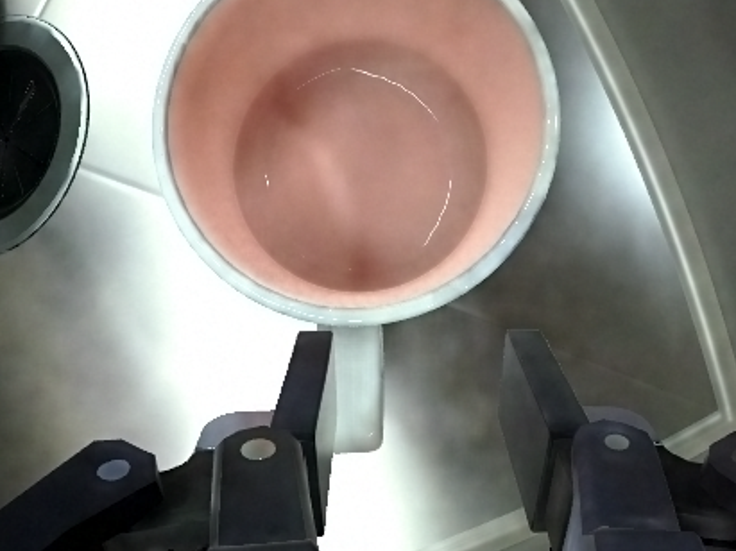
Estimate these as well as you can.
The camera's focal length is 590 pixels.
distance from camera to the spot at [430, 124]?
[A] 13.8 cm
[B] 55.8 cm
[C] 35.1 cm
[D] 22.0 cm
[D] 22.0 cm
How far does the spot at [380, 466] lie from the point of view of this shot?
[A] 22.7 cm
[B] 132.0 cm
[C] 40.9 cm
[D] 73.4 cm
[A] 22.7 cm
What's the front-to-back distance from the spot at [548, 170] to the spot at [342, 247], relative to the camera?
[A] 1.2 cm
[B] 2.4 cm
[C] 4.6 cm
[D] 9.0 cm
[D] 9.0 cm
